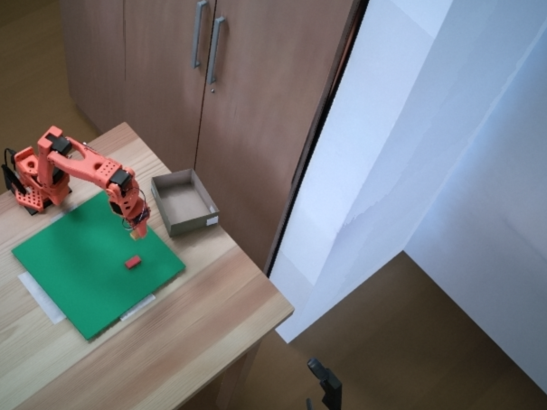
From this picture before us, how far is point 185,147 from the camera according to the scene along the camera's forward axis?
2164mm

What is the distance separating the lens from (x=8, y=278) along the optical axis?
5.291 ft

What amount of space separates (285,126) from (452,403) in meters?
1.16

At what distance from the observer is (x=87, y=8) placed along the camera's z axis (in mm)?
2168

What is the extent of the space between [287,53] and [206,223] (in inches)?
16.32

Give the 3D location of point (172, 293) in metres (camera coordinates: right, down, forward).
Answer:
(-0.210, 0.185, 1.651)

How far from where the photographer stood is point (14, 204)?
1.70 meters

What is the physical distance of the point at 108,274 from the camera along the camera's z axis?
64.54 inches

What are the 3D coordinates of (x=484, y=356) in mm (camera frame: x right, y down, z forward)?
(664, 478, 2504)

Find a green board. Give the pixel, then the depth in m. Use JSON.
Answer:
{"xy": [76, 280], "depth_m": 1.622}

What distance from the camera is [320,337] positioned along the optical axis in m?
2.45

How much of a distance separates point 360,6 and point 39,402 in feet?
3.06

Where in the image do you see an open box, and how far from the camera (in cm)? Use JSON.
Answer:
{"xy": [179, 206], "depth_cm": 175.4}

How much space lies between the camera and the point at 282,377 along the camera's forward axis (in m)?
2.37

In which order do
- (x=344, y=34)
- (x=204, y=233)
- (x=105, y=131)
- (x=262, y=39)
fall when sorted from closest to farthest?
(x=344, y=34)
(x=262, y=39)
(x=204, y=233)
(x=105, y=131)

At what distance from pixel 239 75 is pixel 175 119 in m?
0.42

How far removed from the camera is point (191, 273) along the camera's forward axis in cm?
168.1

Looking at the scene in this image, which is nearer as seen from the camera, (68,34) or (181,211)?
(181,211)

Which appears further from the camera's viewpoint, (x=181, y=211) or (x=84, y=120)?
(x=84, y=120)
